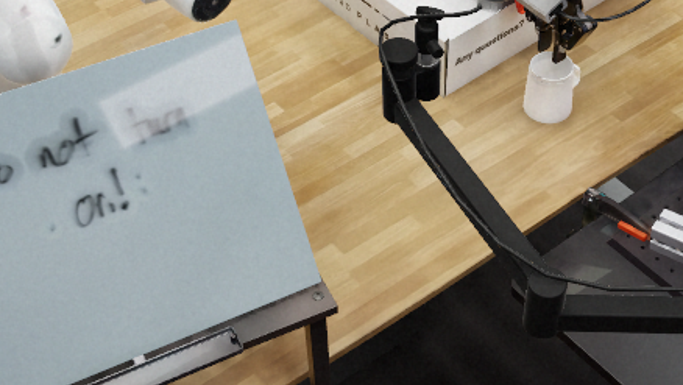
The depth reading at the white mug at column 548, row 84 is 5 feet.
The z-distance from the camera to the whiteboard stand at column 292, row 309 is 4 feet.
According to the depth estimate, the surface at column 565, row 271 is 5 feet from the camera.
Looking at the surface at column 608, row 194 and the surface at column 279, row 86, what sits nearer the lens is the surface at column 279, row 86.
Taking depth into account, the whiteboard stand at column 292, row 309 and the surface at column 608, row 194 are 5 feet apart.
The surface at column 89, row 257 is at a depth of 4 feet.
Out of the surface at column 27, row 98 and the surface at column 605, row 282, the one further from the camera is the surface at column 605, row 282.
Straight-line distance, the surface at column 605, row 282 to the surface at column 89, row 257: 2 feet.
